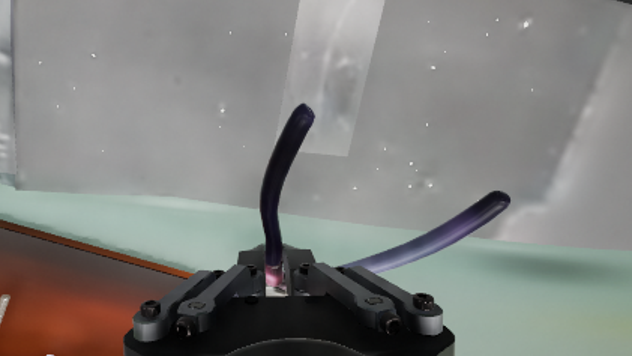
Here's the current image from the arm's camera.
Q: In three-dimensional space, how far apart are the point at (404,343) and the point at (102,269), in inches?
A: 10.4 inches
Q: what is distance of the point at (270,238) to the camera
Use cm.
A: 21.6 centimeters
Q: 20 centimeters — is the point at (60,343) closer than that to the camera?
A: no
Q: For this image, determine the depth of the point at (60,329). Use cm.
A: 31.1 centimeters
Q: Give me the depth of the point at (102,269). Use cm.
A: 30.0 centimeters
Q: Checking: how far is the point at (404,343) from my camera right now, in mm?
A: 118 millimeters
